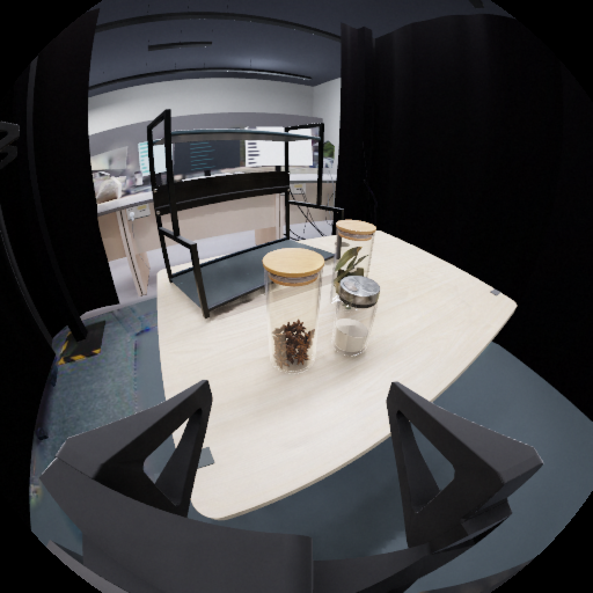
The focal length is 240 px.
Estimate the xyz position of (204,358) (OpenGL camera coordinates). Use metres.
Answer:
(-0.138, -0.093, -0.340)

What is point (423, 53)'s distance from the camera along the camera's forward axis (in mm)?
840

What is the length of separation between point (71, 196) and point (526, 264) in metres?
2.537

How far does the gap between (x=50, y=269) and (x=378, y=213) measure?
91.14 inches

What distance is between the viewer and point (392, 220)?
65.50 inches

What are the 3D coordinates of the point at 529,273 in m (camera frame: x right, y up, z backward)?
(1.328, 0.128, -0.933)

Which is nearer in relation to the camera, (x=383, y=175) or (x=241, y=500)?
(x=241, y=500)

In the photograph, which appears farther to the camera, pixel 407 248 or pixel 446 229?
pixel 446 229

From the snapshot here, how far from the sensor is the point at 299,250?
11.28 inches

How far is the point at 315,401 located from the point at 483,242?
1.391 m

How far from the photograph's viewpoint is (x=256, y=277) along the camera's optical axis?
526 millimetres

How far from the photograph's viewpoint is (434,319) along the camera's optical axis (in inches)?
16.83

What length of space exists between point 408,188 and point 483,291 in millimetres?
1173

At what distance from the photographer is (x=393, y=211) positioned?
162.6 cm

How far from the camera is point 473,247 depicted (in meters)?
1.147

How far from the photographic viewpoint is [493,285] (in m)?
1.126

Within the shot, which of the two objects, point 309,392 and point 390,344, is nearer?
point 309,392
